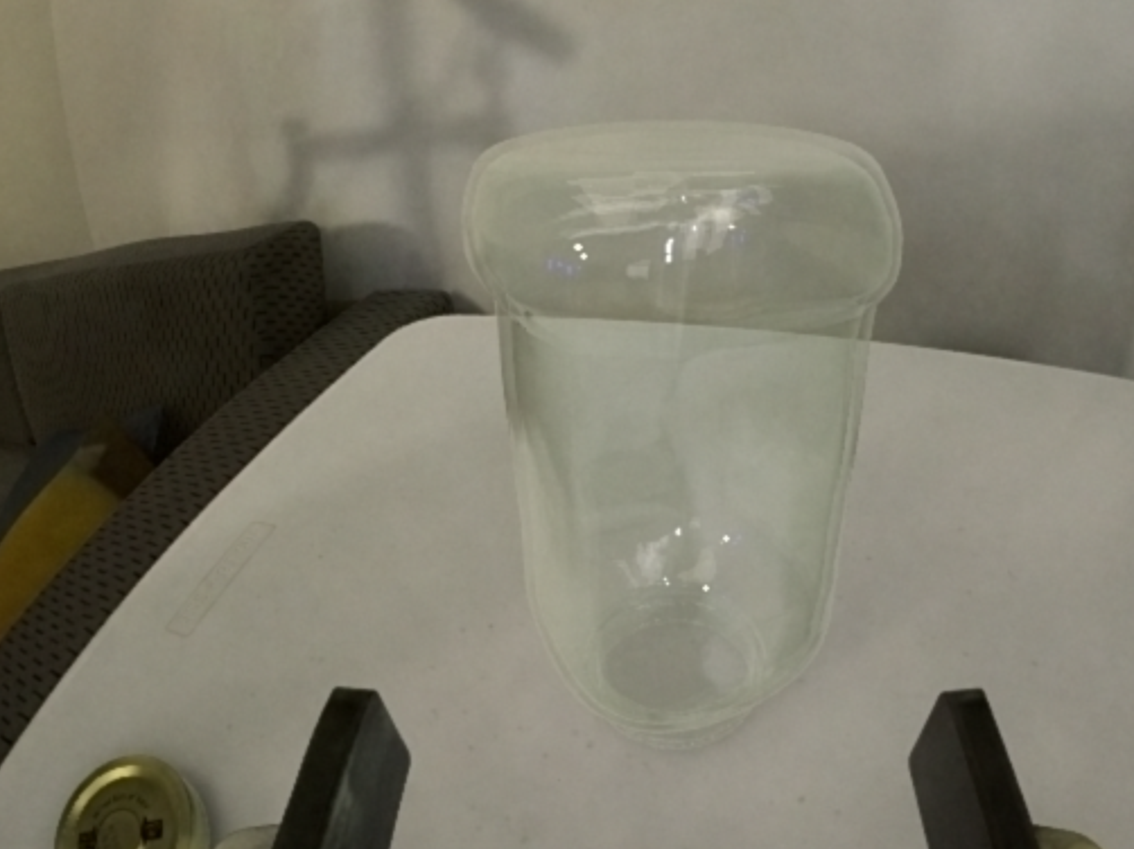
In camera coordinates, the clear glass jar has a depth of 104 mm.
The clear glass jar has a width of 76 mm.
